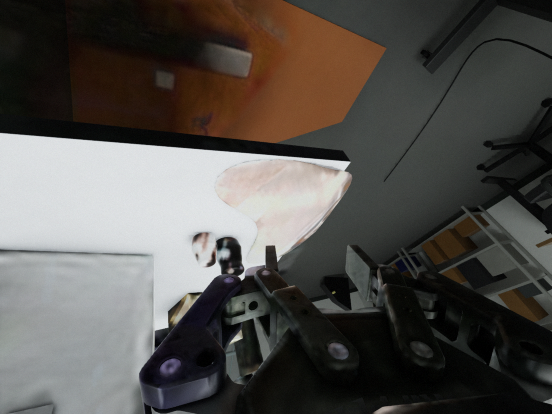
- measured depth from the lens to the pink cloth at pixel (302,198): 41.4 cm
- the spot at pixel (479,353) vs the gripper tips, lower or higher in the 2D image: lower
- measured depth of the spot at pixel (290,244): 56.3 cm
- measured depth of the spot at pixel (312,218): 49.2 cm
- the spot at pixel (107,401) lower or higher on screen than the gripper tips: lower
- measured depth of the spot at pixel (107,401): 28.1 cm
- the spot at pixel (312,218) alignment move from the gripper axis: right: 6.9 cm, down: 6.1 cm
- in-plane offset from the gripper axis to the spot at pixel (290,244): right: 3.0 cm, down: 14.2 cm
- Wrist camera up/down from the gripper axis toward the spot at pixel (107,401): down
